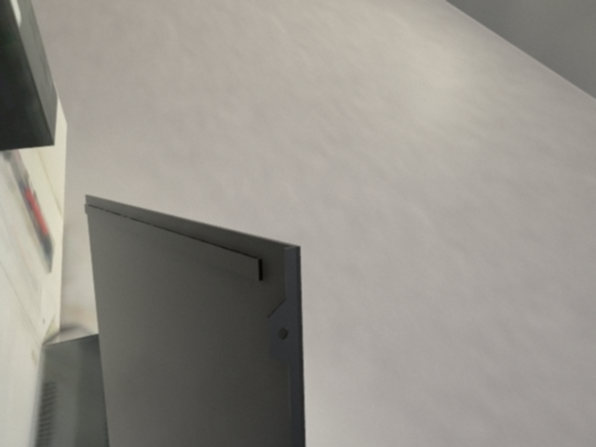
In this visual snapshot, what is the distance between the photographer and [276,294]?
0.564 feet

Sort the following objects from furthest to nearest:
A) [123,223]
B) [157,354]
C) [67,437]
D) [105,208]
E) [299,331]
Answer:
1. [67,437]
2. [105,208]
3. [123,223]
4. [157,354]
5. [299,331]

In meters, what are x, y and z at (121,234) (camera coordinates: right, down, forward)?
(-0.126, 0.008, 0.331)

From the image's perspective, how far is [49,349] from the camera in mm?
770

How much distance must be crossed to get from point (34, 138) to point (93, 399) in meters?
0.396

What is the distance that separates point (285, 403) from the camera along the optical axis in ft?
0.575

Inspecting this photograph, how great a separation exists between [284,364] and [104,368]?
318mm

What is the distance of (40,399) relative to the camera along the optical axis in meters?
0.696

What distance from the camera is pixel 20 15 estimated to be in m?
0.593

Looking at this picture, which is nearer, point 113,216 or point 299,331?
point 299,331

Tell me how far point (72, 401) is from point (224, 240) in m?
0.638

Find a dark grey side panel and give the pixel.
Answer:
(216, 369)

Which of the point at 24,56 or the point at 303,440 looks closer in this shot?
the point at 303,440

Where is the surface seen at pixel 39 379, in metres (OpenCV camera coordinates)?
(-0.404, 0.244, 0.723)

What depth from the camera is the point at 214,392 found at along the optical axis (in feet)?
0.749

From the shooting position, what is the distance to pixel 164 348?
0.928 ft

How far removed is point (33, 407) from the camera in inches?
26.96

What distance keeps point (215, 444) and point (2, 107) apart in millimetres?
592
